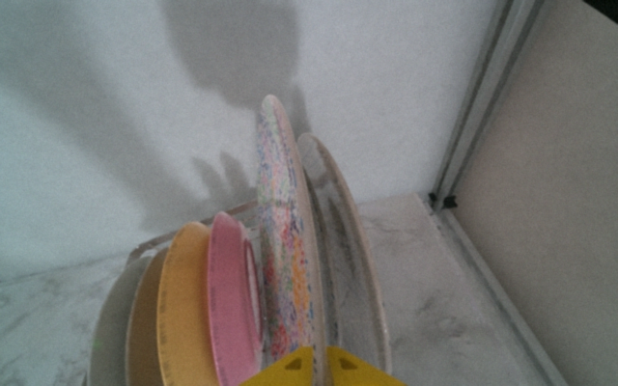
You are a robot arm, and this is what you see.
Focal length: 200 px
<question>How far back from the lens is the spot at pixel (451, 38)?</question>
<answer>0.204 m.</answer>
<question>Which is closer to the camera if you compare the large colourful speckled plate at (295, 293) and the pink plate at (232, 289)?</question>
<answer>The large colourful speckled plate.</answer>
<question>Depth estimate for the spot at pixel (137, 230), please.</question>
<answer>0.413 m.</answer>
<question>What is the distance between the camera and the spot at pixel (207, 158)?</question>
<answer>0.292 m.</answer>
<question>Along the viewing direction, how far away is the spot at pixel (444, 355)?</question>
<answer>0.240 m.</answer>
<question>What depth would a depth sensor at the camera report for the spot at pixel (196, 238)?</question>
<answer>0.209 m.</answer>
